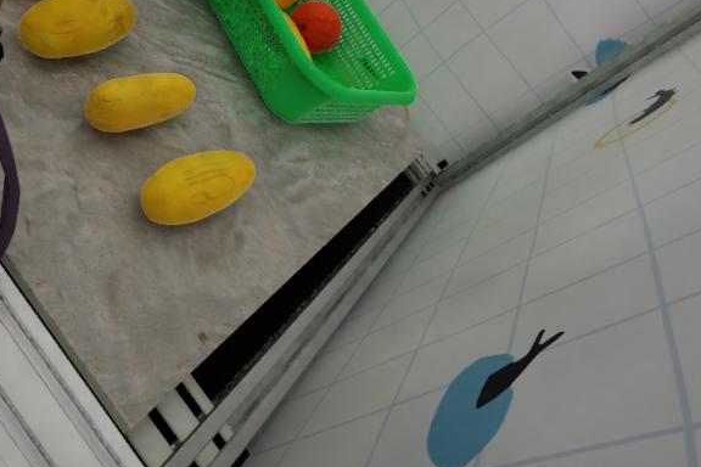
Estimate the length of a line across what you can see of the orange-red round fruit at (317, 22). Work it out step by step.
True span: about 7.4 cm
Endpoints: (306, 2), (331, 47)
Apparent span = sqrt((331 - 306)^2 + (47 - 2)^2) = 51 px
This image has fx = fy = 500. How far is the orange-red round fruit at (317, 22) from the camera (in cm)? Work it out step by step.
Depth = focal length * true span / apparent span = 500 * 7.4 / 51 = 72.5 cm
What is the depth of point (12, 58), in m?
0.42
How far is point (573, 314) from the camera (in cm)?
27.3
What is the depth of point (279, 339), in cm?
48.6
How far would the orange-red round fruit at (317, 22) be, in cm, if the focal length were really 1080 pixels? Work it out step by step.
Depth = focal length * true span / apparent span = 1080 * 7.4 / 51 = 156.7 cm
